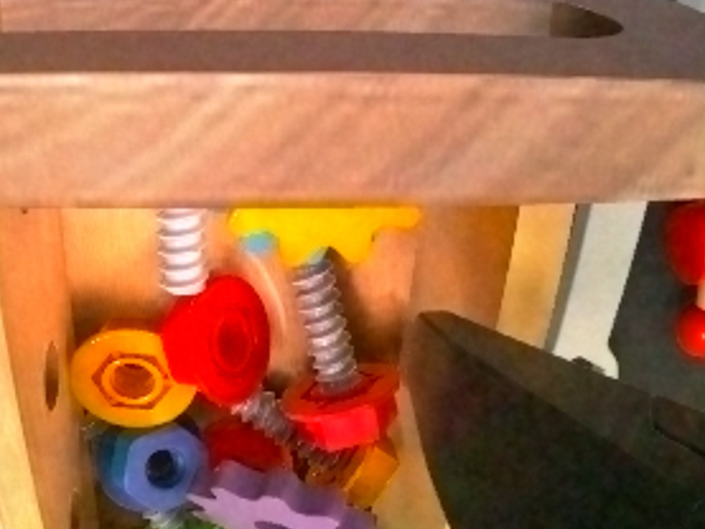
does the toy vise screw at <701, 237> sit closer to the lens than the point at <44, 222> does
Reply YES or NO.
NO.
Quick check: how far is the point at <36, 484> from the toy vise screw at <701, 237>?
From the point at <36, 484> to the toy vise screw at <701, 237> it is 19.0 centimeters.
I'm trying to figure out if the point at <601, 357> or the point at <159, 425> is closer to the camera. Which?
From the camera's viewpoint, the closer of the point at <601, 357> and the point at <159, 425> is the point at <159, 425>.
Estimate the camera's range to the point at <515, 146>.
The distance from the camera to the point at <515, 146> is 6.4 centimeters.
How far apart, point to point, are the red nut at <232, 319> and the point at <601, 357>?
The real-world distance between the red nut at <232, 319> and the point at <601, 357> is approximately 12.4 centimeters.
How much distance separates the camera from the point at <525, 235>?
The point at <525, 235> has a depth from the camera of 13.8 centimeters.
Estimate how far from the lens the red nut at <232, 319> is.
The red nut at <232, 319> lies at roughly 19.4 centimeters from the camera.
